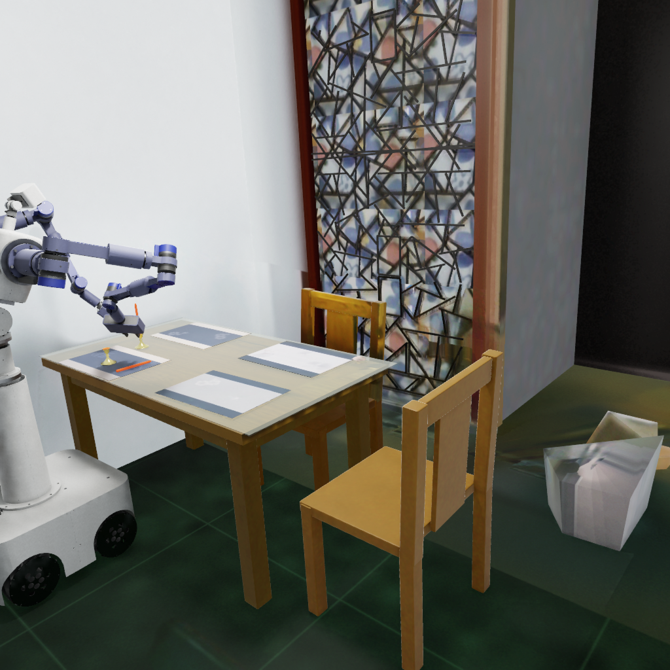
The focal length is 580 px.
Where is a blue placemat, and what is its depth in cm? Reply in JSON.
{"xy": [218, 336], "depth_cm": 295.2}
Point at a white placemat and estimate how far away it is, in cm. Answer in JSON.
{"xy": [316, 361], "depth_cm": 249.8}
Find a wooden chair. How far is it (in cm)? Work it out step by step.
Position in the image: (387, 494)
Edges: (300, 501), (491, 512)
Apparent size = sqrt((491 - 300)**2 + (512 - 501)**2) = 191 px
True size ~ 67.8 cm
Distance = focal length * true size / apparent size = 580 * 67.8 / 191 = 205.9 cm
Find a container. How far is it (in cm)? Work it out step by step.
Position in the image: (575, 493)
Edges: (603, 441), (614, 549)
Apparent size = sqrt((614 - 603)**2 + (549 - 441)**2) = 109 px
True size ~ 45.1 cm
Distance = focal length * true size / apparent size = 580 * 45.1 / 109 = 240.0 cm
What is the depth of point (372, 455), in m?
2.287
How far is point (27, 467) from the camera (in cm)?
229.8
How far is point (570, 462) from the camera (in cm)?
248.8
